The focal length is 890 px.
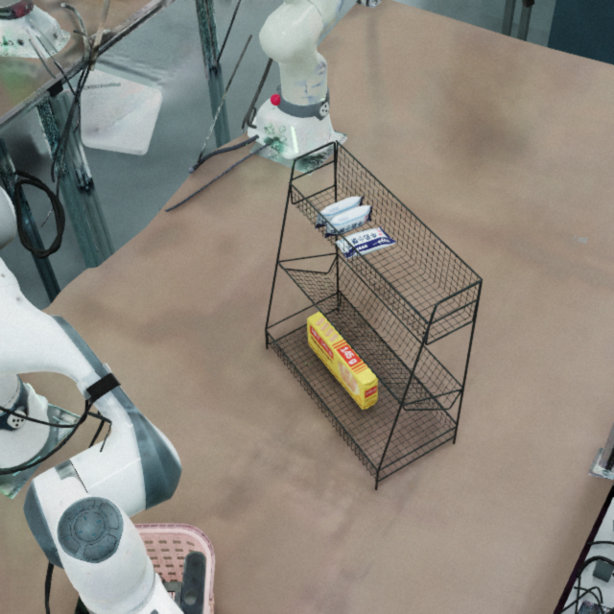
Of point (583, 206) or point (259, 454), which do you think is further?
point (583, 206)

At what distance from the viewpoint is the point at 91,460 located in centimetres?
102.6

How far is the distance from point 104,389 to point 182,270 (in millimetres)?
943

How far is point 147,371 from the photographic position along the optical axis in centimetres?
179.2

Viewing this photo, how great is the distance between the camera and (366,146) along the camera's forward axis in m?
2.221

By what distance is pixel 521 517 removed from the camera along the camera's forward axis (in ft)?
5.096

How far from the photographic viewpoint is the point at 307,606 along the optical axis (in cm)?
146.5

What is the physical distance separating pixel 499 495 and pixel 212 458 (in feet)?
1.727

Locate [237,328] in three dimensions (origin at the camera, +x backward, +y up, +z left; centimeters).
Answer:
(-185.5, -4.5, 14.5)

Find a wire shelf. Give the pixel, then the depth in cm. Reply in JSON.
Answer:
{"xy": [431, 319], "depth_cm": 131.4}

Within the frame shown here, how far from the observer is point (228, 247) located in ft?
6.591

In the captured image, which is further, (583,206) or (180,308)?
(583,206)

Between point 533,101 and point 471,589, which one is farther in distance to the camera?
point 533,101

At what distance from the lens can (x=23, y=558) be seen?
5.053 feet

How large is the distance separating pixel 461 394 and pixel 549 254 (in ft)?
1.851

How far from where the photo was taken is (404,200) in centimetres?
208.8

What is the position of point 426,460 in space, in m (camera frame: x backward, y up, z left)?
(-1.635, -0.281, -0.220)

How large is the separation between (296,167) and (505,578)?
3.642 ft
